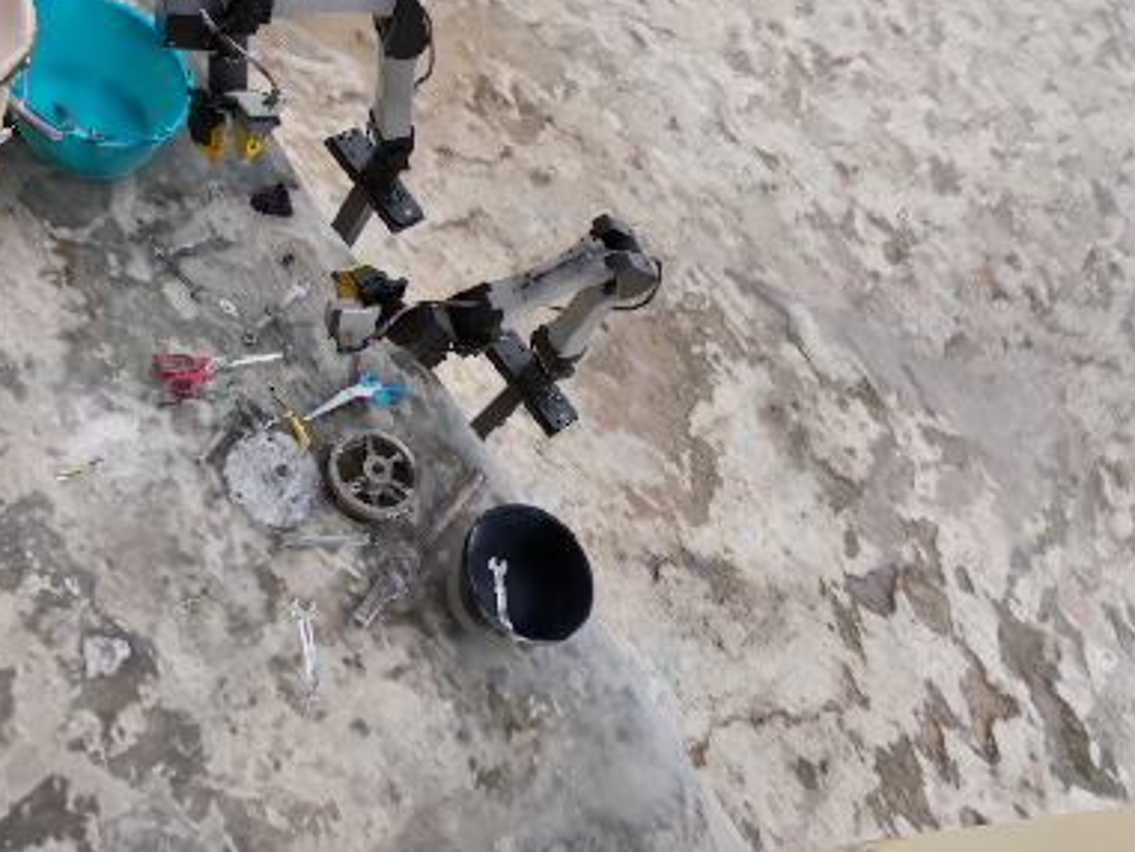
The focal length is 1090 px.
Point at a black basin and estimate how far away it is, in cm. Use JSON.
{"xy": [522, 534], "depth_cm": 176.6}
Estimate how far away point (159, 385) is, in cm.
162.4
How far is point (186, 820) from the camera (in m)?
1.401
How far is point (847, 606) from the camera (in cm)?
296.7
